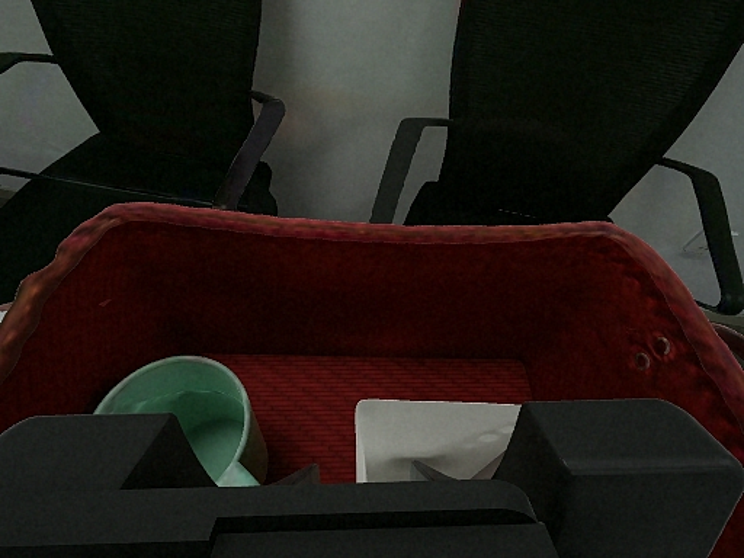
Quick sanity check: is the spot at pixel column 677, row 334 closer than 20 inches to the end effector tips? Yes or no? yes
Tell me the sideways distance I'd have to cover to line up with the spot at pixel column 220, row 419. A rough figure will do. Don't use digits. left five inches
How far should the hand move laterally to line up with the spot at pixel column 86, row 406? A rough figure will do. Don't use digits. left seven inches
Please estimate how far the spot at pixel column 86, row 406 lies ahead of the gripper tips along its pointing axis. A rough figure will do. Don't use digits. three inches
